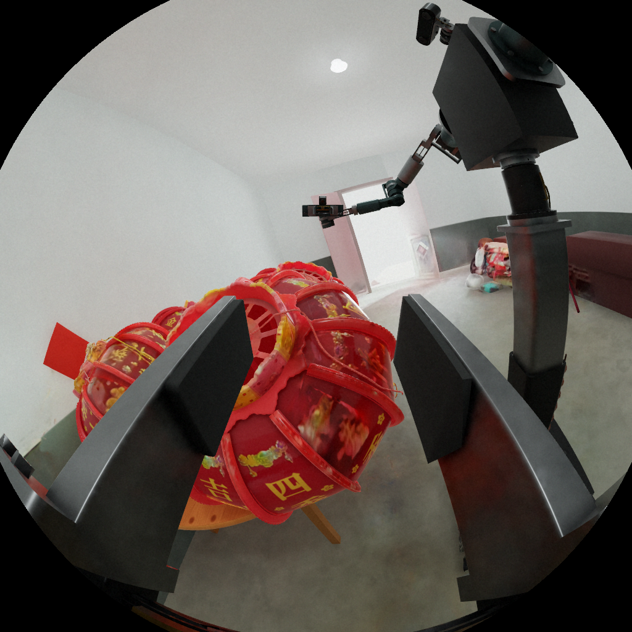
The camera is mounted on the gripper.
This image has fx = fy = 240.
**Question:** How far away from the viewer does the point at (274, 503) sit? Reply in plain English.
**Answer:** The camera is separated from the point at (274, 503) by 29.7 centimeters.

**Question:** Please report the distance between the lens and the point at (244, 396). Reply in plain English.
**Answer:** Looking through the camera, the point at (244, 396) is about 30.7 centimeters away.

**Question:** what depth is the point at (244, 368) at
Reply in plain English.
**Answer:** The point at (244, 368) is at a depth of 7.1 centimeters.

